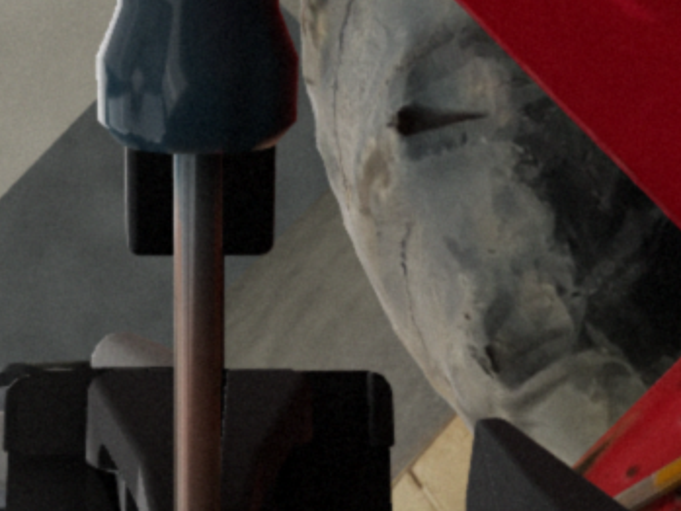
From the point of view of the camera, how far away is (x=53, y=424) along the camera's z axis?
9.46 inches

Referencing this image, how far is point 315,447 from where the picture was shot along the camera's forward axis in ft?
0.886

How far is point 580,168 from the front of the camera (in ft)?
2.243

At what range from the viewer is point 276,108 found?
14.7 cm

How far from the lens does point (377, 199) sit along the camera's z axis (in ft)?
2.424

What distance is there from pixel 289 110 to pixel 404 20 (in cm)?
55.7

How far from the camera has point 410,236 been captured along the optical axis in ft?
2.510

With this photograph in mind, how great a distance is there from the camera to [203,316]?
0.162 meters

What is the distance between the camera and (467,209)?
71.5 cm

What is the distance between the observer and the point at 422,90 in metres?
0.673

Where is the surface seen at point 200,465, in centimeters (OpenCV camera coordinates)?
(-2.4, 3.5, 16.9)

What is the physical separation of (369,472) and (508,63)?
0.447 metres

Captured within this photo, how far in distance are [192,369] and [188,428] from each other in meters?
0.010

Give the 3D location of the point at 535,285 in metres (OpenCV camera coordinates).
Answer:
(0.136, 0.019, 0.712)

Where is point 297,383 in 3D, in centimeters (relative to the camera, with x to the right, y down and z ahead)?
(-1.1, 3.0, 23.7)
